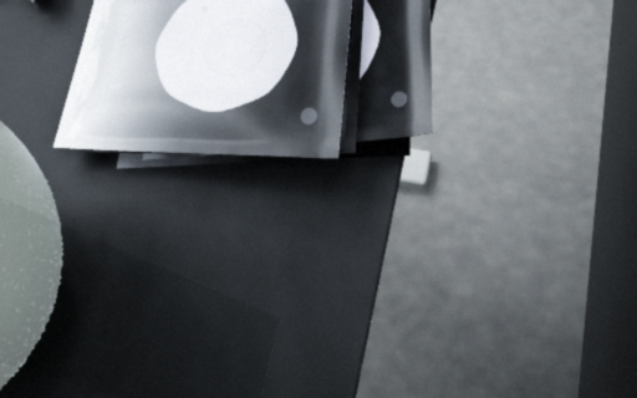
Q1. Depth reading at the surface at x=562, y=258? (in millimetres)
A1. 1182 millimeters

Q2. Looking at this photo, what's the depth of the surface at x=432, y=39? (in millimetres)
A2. 1385 millimeters

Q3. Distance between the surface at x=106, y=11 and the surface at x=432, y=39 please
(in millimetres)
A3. 1048 millimeters

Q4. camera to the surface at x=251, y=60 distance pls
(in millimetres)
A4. 383 millimeters

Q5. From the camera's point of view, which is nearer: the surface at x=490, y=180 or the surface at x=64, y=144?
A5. the surface at x=64, y=144

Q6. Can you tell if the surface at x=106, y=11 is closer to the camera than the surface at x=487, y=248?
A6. yep

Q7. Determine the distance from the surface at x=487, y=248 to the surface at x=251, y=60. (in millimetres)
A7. 901 millimeters

